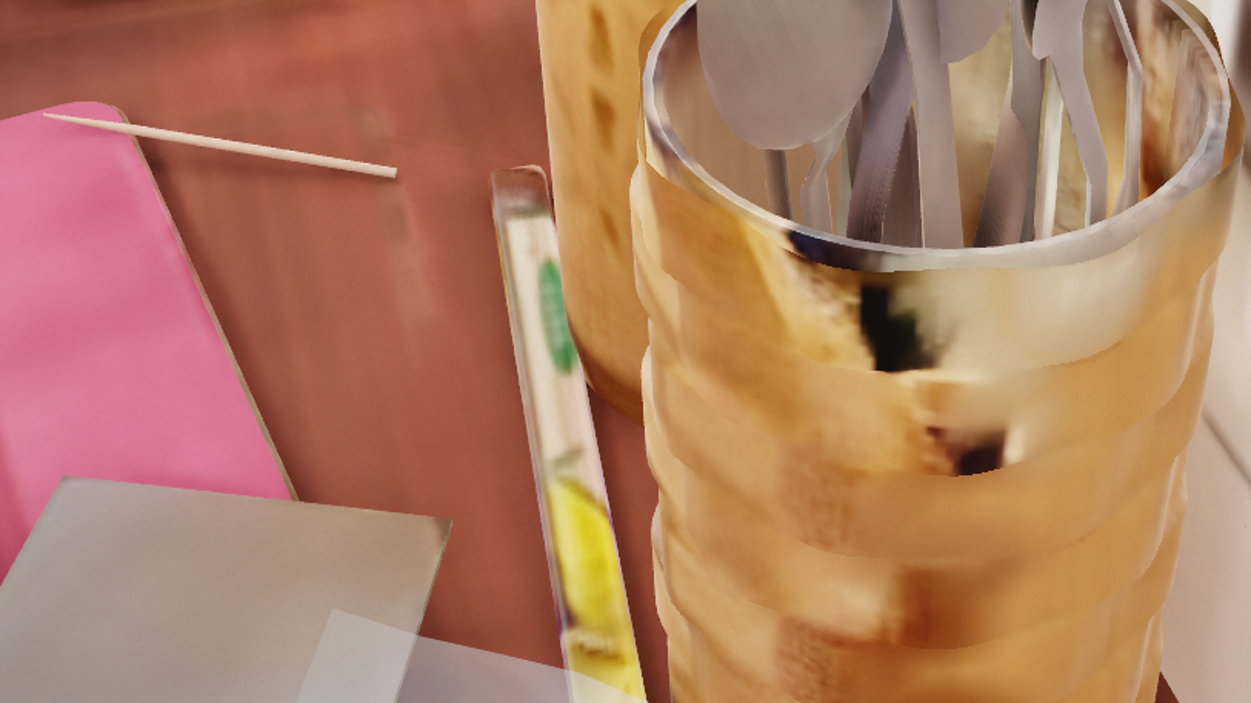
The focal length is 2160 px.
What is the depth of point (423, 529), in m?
0.407
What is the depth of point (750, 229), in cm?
30.1
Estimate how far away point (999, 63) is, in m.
0.373
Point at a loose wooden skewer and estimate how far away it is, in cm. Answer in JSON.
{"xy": [142, 133], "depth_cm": 53.3}
